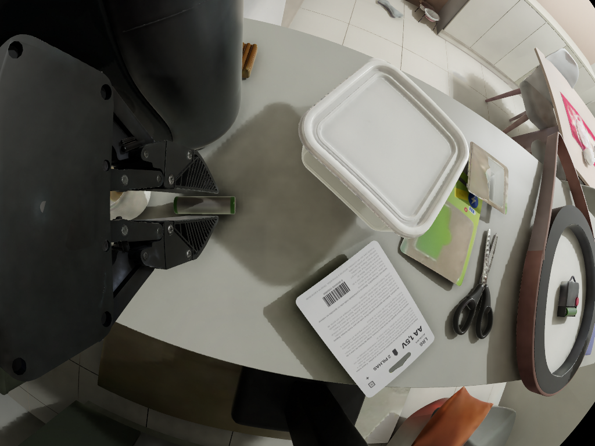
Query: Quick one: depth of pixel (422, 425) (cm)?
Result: Around 107.1 cm
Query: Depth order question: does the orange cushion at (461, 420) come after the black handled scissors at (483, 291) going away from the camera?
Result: Yes
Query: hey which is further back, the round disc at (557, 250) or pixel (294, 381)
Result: Pixel (294, 381)
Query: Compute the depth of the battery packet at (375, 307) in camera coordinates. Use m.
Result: Around 0.206 m
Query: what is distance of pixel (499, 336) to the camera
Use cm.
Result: Around 24.5 cm
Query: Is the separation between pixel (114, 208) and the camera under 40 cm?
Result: Yes
